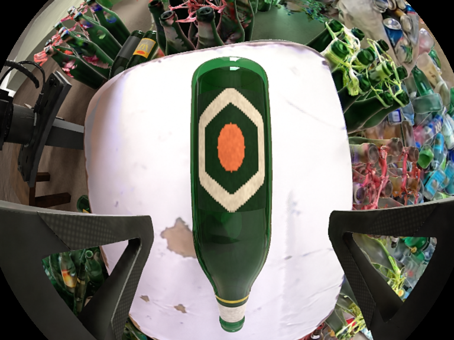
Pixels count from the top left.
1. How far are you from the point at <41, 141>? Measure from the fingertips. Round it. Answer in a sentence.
From the fingertips, the distance to the point at <41, 141> comes to 34 centimetres.
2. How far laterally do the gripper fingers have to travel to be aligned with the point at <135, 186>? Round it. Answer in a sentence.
To line the gripper up with the point at <135, 186>, it needs to move 11 centimetres left.
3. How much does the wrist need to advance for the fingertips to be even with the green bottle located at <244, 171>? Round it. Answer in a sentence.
The along-axis distance from the fingertips to the green bottle located at <244, 171> works out to 3 centimetres.
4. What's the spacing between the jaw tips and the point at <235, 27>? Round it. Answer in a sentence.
The distance from the fingertips to the point at <235, 27> is 36 centimetres.
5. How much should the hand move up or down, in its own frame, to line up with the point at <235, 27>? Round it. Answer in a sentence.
The up/down offset of the point at <235, 27> from the tool axis, in the gripper's frame, is 28 centimetres up.
